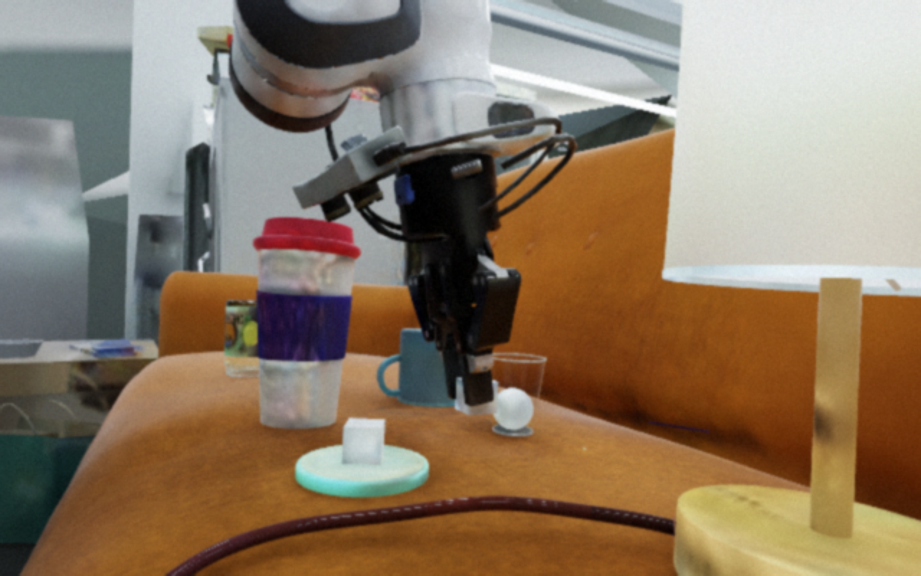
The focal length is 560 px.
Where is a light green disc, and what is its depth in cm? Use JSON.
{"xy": [406, 464], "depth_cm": 36.1}
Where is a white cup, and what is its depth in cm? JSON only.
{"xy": [304, 311], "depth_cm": 48.0}
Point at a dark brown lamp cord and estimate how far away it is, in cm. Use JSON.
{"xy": [479, 501], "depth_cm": 27.3}
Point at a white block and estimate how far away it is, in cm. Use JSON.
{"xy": [491, 409], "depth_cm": 42.7}
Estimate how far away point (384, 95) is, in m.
0.398
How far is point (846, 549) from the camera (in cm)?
21.4
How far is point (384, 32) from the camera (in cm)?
35.1
